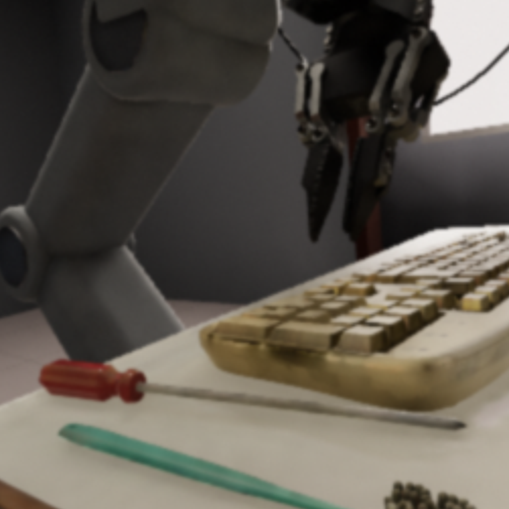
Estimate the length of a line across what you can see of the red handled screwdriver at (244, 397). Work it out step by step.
Real size ≈ 19.6 cm
Edge pixels: (40, 375), (462, 422)
Apparent size = √((462 − 40)² + (422 − 375)²) = 425 px
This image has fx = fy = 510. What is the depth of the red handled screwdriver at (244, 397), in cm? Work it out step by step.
Distance from the camera = focal length × real size / apparent size = 510 × 19.6 / 425 = 23.5 cm
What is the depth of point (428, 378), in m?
0.197
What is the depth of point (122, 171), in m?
0.684
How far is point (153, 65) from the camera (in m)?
0.543
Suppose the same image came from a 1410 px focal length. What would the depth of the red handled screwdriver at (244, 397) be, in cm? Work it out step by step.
Distance from the camera = focal length × real size / apparent size = 1410 × 19.6 / 425 = 65.0 cm
